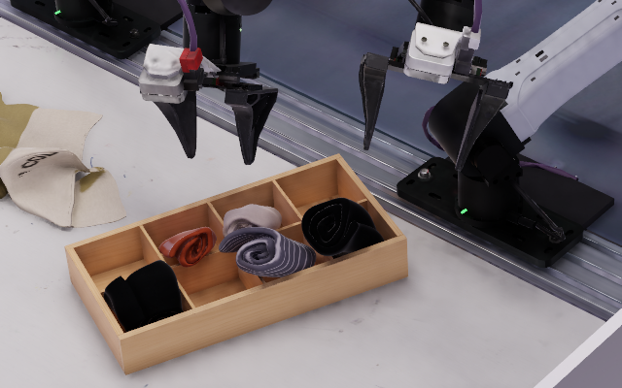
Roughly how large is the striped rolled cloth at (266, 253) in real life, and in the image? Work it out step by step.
Real size ≈ 8.2 cm
Edges: (227, 235), (301, 270)
Apparent size = sqrt((301 - 227)^2 + (270 - 235)^2) = 82 px
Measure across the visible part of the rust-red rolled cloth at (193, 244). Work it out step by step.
Real size ≈ 5.3 cm
Edges: (168, 257), (215, 234)
Apparent size = sqrt((215 - 168)^2 + (257 - 234)^2) = 52 px
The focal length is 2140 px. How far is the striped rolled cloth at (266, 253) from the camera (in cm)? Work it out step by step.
Depth = focal length * real size / apparent size = 2140 * 8.2 / 82 = 214.0 cm
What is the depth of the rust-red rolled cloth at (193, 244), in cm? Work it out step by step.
Depth = focal length * real size / apparent size = 2140 * 5.3 / 52 = 218.1 cm
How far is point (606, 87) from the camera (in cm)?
239.0
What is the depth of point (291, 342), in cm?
210.0
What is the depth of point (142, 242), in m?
2.184
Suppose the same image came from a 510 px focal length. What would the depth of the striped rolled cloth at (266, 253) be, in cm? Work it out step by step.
Depth = focal length * real size / apparent size = 510 * 8.2 / 82 = 51.0 cm
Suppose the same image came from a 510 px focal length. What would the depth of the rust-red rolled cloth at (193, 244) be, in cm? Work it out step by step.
Depth = focal length * real size / apparent size = 510 * 5.3 / 52 = 52.0 cm
